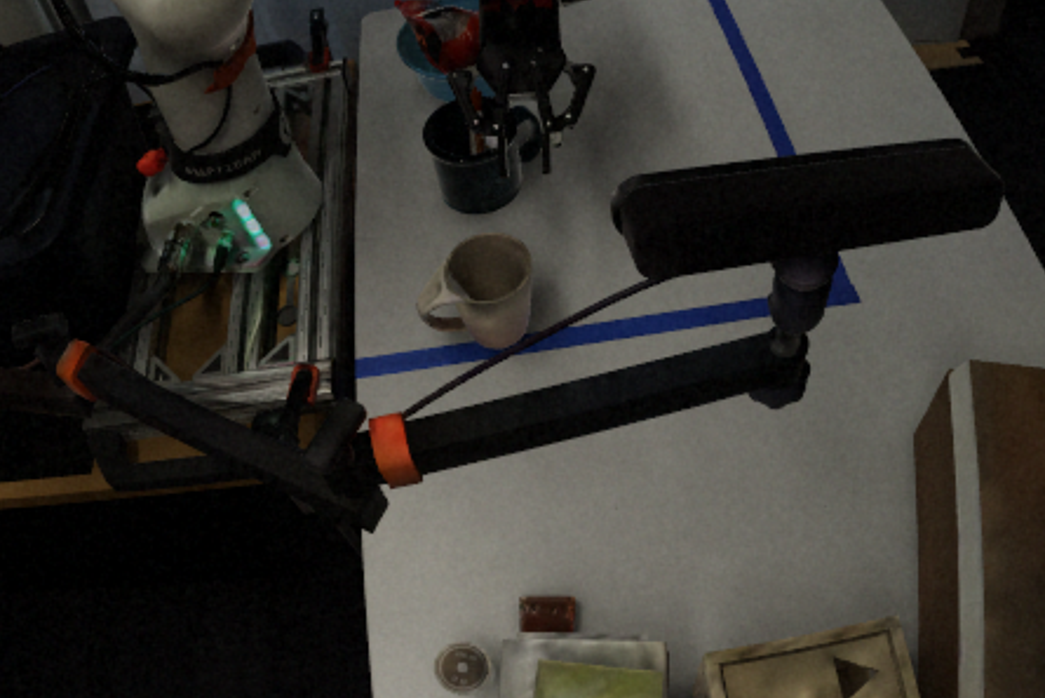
The estimated width of the beige cup at (499,273) is 9.3 centimetres.
From the lens, the wooden shape sorter at (813,680) is about 54.3 centimetres away.
